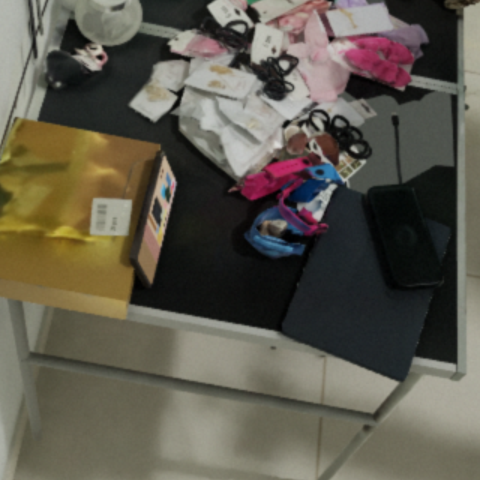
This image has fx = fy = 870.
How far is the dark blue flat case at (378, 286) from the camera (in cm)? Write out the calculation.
Real span ~ 16.1 cm
Opposite edges: (307, 258), (428, 306)
Span in the image = sqrt((428 - 307)**2 + (306 - 258)**2) = 130 px
Depth = focal length * real span / span in the image = 870 * 16.1 / 130 = 107.7 cm
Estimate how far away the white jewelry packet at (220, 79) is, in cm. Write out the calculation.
Real span ~ 8.3 cm
Opposite edges: (195, 72), (250, 88)
Span in the image = sqrt((250 - 195)**2 + (88 - 72)**2) = 57 px
Depth = focal length * real span / span in the image = 870 * 8.3 / 57 = 126.7 cm
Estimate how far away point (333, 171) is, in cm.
109.9
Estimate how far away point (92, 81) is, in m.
1.21
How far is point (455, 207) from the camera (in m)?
1.18
